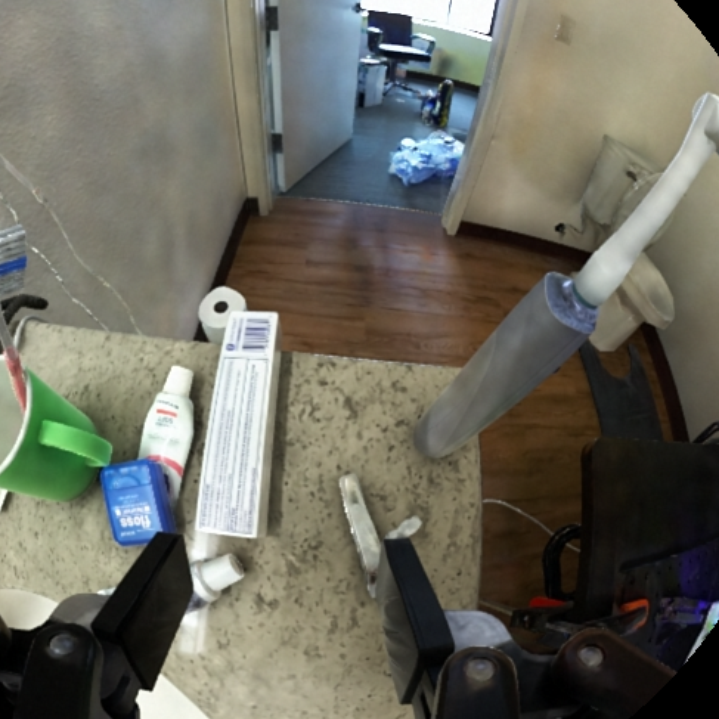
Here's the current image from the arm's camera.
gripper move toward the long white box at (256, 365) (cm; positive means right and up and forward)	-3, +4, +13
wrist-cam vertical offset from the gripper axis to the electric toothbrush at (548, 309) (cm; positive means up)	+7
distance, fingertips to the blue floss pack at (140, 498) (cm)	14
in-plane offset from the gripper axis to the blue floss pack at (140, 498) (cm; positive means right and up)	-9, -4
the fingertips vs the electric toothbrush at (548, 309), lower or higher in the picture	lower
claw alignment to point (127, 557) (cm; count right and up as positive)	-11, -9
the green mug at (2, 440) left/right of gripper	left
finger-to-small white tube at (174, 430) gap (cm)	15
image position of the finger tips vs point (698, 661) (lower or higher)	higher
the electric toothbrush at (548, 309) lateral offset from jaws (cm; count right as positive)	+8
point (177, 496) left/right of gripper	left
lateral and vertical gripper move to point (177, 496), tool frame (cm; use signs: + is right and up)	-8, -5
